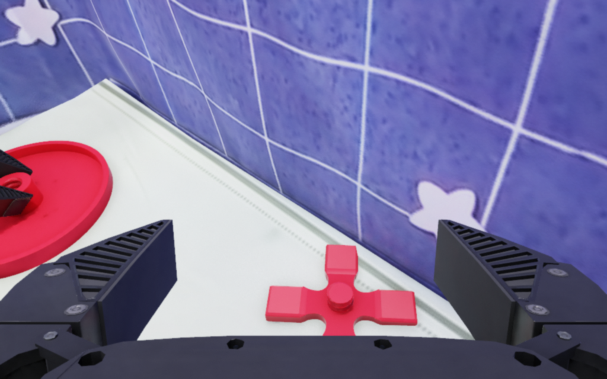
(1) How far is pixel (58, 336) from me, looking through this camera? (in inches)
Solution: 3.9 in
(2) Depth to pixel (37, 365), please. (in inches)
Solution: 3.8 in
(3) Depth estimate for pixel (306, 369), please. (in inches)
Solution: 2.6 in
